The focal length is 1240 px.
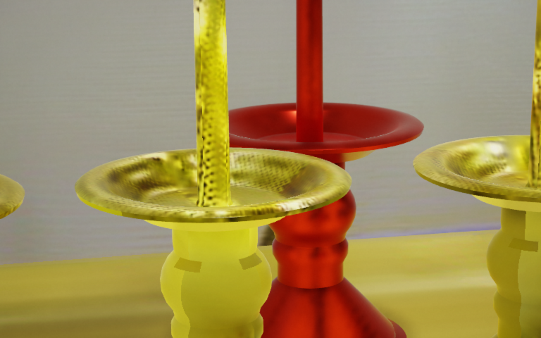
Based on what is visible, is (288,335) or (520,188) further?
(288,335)

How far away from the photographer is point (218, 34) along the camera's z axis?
31.6cm

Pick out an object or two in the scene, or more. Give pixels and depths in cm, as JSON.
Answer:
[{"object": "gold candle holder", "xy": [203, 291], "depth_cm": 32.1}]

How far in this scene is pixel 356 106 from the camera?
0.424 meters

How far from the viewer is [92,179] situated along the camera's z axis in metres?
0.325

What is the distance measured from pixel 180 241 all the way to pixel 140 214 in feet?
0.099

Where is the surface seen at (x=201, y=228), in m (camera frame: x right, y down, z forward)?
(-0.017, 0.015, 0.310)

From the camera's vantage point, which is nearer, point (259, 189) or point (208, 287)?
point (208, 287)

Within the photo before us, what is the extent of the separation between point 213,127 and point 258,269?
0.130 feet

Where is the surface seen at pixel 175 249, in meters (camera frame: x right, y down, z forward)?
(-0.025, 0.021, 0.329)

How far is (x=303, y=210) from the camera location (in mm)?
302

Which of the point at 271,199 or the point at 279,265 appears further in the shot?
the point at 279,265

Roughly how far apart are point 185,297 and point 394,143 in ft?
0.290

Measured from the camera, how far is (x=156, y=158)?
352mm

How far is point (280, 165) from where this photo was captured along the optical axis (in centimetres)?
34.9

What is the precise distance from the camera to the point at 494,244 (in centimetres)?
34.9

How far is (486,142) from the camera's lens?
372 mm

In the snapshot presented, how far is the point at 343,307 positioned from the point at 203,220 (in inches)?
4.65
